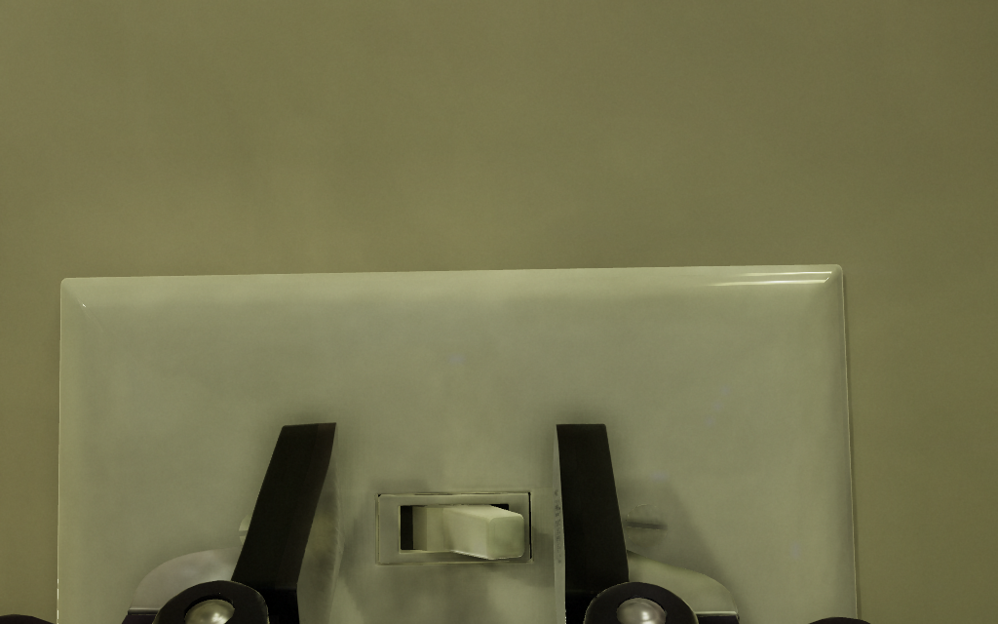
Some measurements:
planar gripper move to point (905, 56) ... 2.9 inches to the right / 2.0 inches up.
horizontal and vertical TCP correction for point (237, 245) ... 1.4 inches to the left / 0.9 inches up.
point (353, 447) left/right of gripper ... Left.
end effector to point (237, 245) axial ... 1.3 inches.
